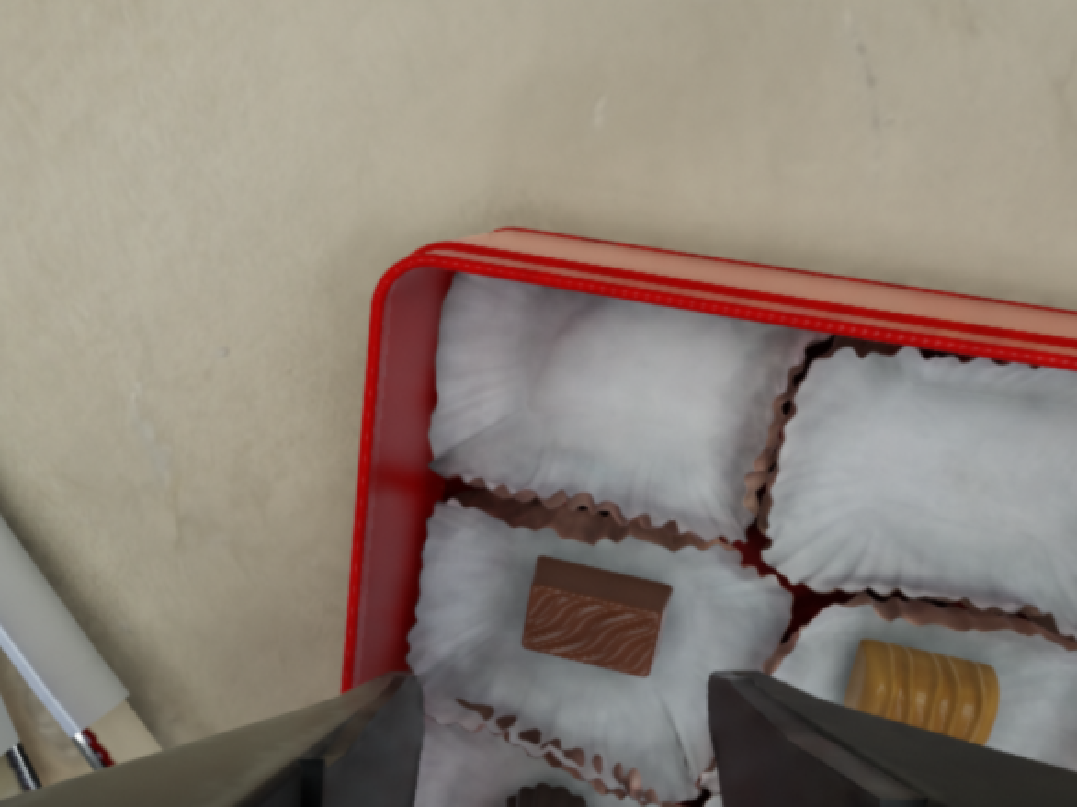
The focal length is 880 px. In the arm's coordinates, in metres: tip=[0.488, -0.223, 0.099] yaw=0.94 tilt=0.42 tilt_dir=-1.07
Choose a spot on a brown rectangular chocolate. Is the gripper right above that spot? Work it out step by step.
Brown rectangular chocolate: at (633, 631)
Where the gripper would land: (630, 548)
Error right in the picture ~ 0.003 m
Error up in the picture ~ -0.015 m
Picture right, in the arm's axes = (cos(yaw), sin(yaw)) = (cos(0.94), sin(0.94)) = (0.590, 0.808)
Picture up, in the arm's axes = (-sin(yaw), cos(yaw)) = (-0.808, 0.590)
Move = error right * picture right + error up * picture up = 0.003 * (0.590, 0.808) + (-0.015) * (-0.808, 0.590) = (0.014, -0.006) m
Target = tip + move = (0.488, -0.223) + (0.014, -0.006) = (0.502, -0.229) m
Length of the move = sqrt(0.014**2 + (-0.006)**2) = 0.015 m
Lined up (within 0.02 m)? 0.015 < 0.02, so yes
